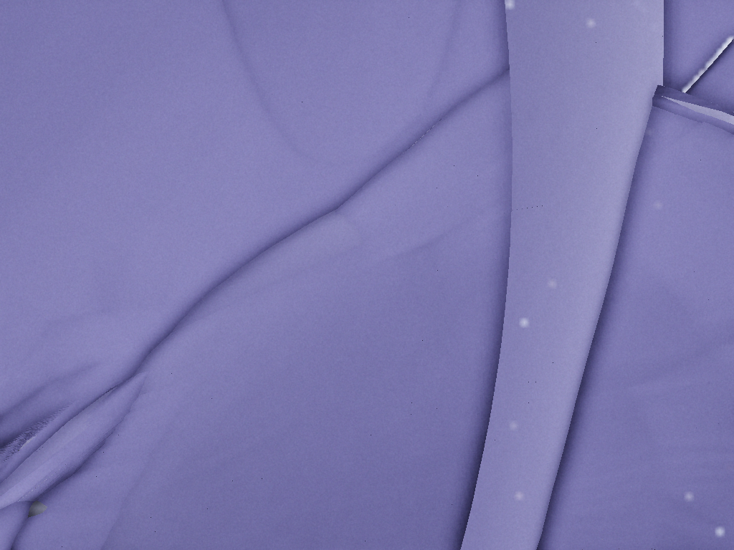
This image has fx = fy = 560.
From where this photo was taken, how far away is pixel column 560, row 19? 20 millimetres
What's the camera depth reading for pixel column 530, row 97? 18 millimetres
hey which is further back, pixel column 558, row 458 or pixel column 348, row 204 pixel column 348, row 204
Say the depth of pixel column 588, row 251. 24 millimetres
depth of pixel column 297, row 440 30 millimetres
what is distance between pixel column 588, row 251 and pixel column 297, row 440 17 millimetres
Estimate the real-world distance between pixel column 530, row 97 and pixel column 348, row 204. 29 millimetres
